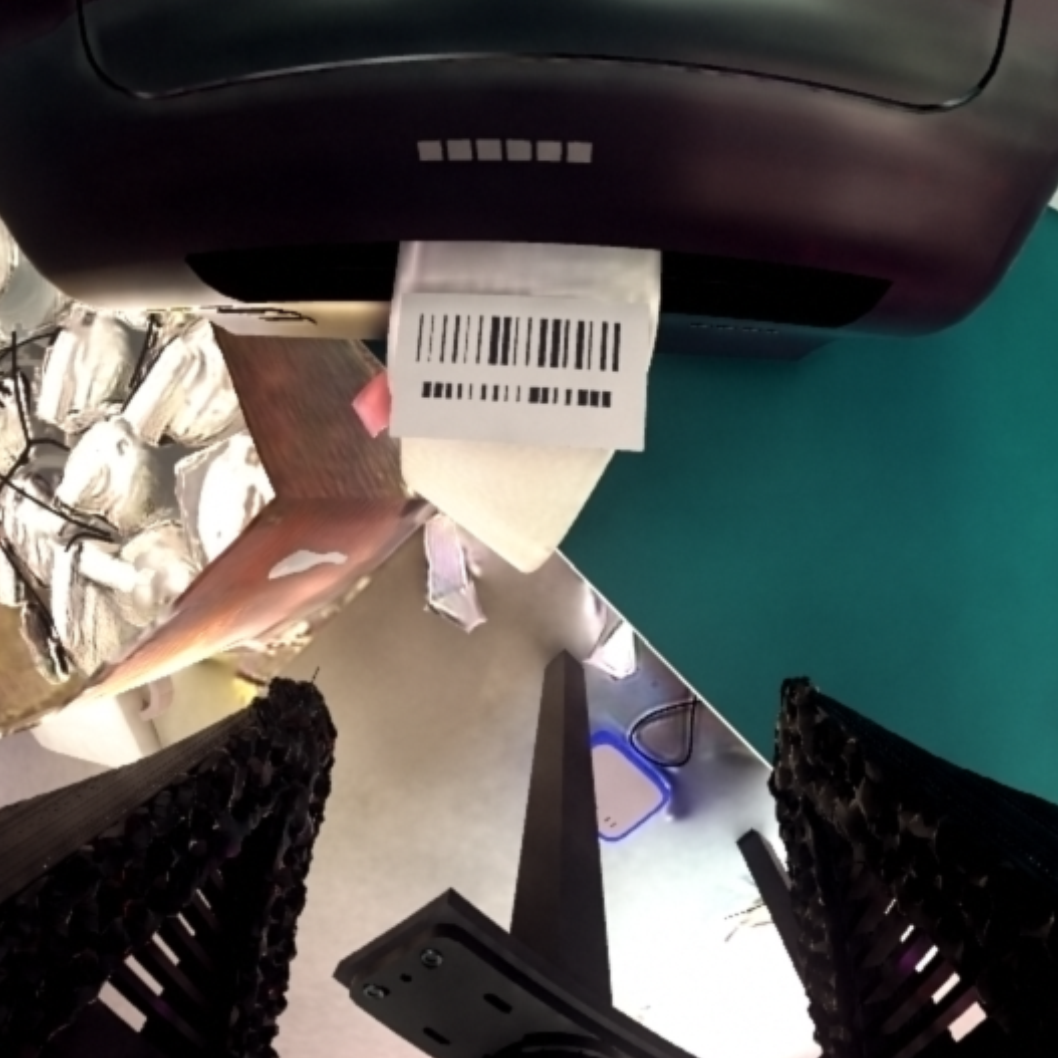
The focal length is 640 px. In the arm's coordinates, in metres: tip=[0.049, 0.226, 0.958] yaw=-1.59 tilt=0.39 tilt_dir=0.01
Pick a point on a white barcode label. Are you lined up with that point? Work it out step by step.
White barcode label: at (450, 378)
Spot straight below the gripper: (565, 512)
Offset right in the image ≈ -0.023 m
Offset up in the image ≈ 0.061 m
Image right, in the arm's axes = (cos(yaw), sin(yaw)) = (cos(-1.59), sin(-1.59)) = (-0.019, -1.000)
Image up, in the arm's axes = (-sin(yaw), cos(yaw)) = (1.000, -0.019)
Move = offset right × image right + offset up × image up = -0.023 × (-0.019, -1.000) + 0.061 × (1.000, -0.019) = (0.061, 0.022) m
Target = tip + move = (0.049, 0.226) + (0.061, 0.022) = (0.110, 0.248) m
Distance to move = √(0.061² + 0.022²) = 0.065 m
Lined up (within 0.02 m)? 0.065 ≥ 0.02, so no
